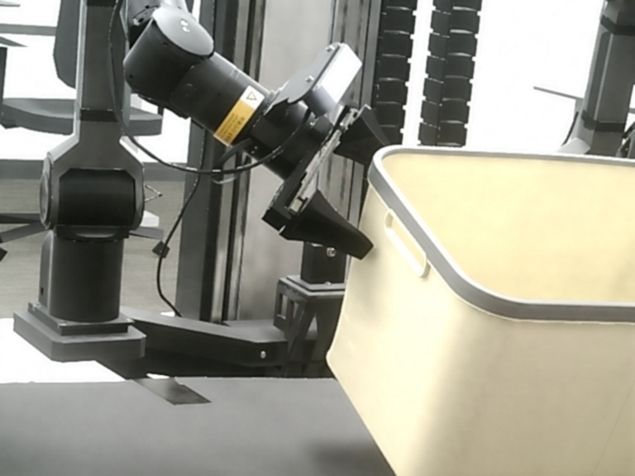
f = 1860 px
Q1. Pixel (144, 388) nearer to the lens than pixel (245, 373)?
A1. Yes.

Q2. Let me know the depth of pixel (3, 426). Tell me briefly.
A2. The depth is 1.61 m.

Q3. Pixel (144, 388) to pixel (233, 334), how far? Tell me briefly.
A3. That's roughly 0.29 m.

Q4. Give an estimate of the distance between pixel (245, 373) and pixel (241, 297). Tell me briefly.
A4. About 0.09 m.

